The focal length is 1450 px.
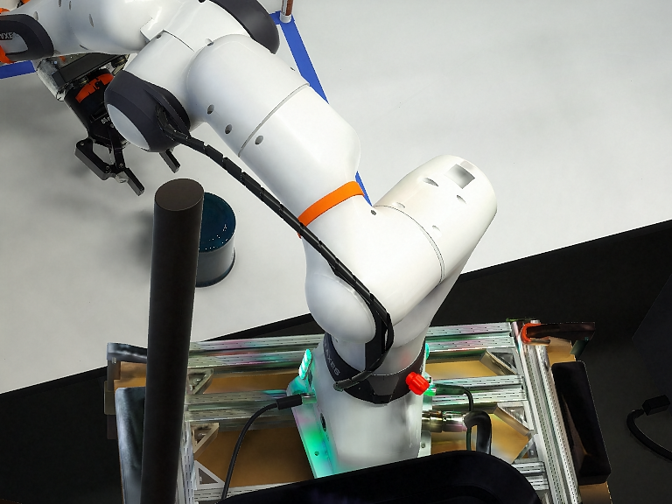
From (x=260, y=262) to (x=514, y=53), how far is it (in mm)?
569

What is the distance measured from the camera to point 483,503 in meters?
1.59

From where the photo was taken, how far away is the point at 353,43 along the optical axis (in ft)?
7.43

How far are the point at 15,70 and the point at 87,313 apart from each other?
1.407ft

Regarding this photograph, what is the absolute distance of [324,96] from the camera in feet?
7.23

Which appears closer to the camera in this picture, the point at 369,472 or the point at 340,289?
the point at 340,289

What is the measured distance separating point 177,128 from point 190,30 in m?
0.11

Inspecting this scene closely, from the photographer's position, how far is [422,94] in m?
2.23

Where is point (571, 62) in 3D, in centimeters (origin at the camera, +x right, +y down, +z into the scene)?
(37.3, -29.9, 229.7)

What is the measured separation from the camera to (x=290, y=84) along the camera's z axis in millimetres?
1533

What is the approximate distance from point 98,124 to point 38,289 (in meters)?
0.24

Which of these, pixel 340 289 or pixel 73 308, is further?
pixel 73 308

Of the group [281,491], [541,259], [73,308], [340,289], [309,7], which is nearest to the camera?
[340,289]

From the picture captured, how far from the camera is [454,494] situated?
158.9 cm

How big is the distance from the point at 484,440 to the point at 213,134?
2.150ft

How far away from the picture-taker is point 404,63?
2.26 m

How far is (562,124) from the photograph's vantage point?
7.314 ft

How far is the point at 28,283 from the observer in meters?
1.98

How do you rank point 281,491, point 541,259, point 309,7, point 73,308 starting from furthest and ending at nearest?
point 309,7
point 541,259
point 73,308
point 281,491

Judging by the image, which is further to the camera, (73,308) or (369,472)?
(73,308)

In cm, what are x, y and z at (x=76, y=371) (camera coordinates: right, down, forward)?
(-34.2, 15.7, 191.6)

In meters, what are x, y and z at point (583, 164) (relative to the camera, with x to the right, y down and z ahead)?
(0.373, -0.133, 2.194)

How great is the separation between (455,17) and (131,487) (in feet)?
3.22
